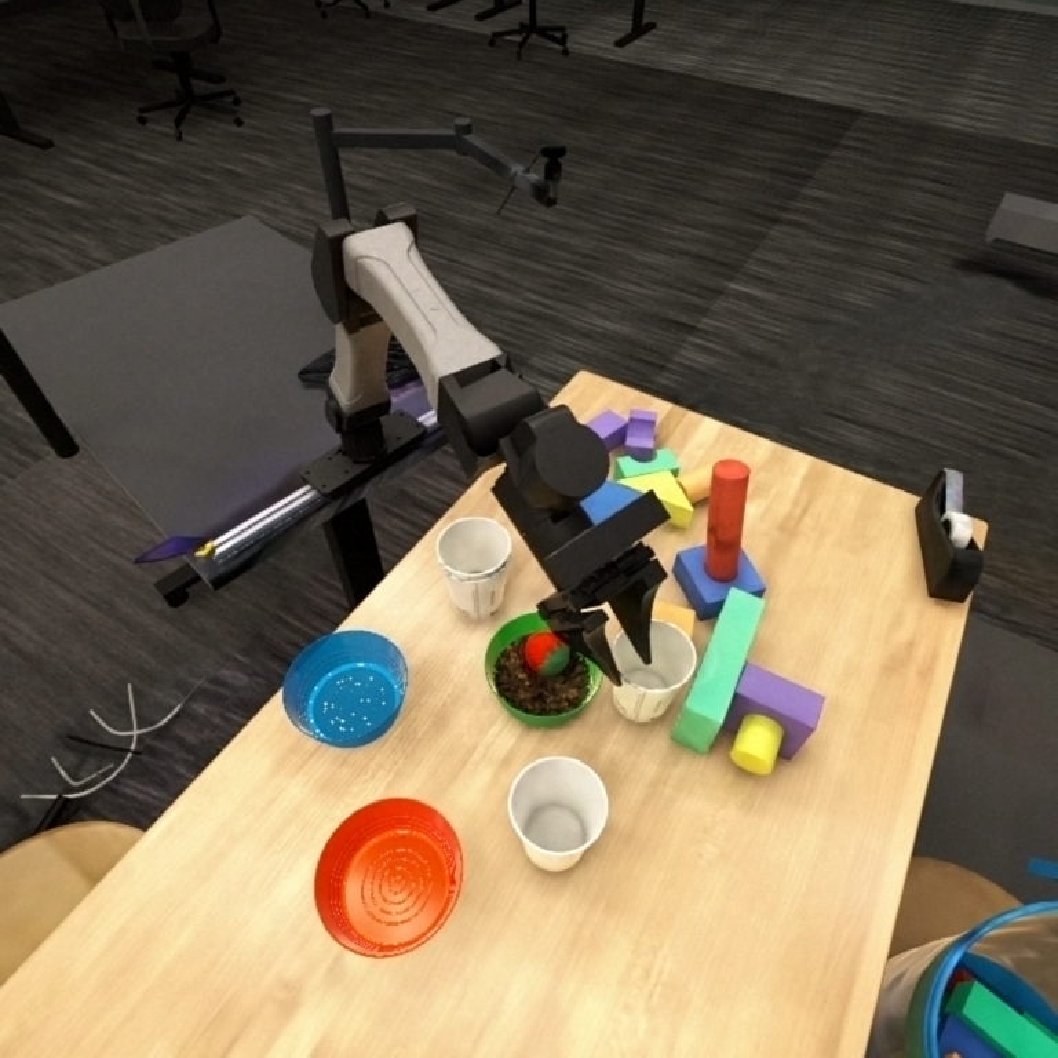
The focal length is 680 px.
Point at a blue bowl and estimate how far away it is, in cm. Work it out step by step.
Location: (328, 699)
Opposite edges: (326, 743), (363, 631)
Size in pixels = sqrt((363 - 326)^2 + (743 - 631)^2) = 118 px
True size ≈ 12.2 cm
Distance = focal length * true size / size in pixels = 680 * 12.2 / 118 = 70.3 cm
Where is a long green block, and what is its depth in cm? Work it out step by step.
Location: (740, 620)
Opposite edges: (688, 747), (751, 595)
Size in pixels = sqrt((751 - 688)^2 + (747 - 595)^2) = 165 px
True size ≈ 16.6 cm
Distance = focal length * true size / size in pixels = 680 * 16.6 / 165 = 68.4 cm
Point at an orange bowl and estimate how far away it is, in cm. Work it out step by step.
Location: (364, 864)
Opposite edges: (314, 878), (462, 878)
Size in pixels = 462 - 314 = 148 px
True size ≈ 12.0 cm
Distance = focal length * true size / size in pixels = 680 * 12.0 / 148 = 55.1 cm
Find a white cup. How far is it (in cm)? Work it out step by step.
Location: (486, 546)
Opposite edges: (437, 548), (511, 548)
Size in pixels = 511 - 437 = 74 px
True size ≈ 7.8 cm
Distance = focal length * true size / size in pixels = 680 * 7.8 / 74 = 71.7 cm
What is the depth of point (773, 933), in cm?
57.1
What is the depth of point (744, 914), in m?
0.580
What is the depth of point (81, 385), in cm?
119.4
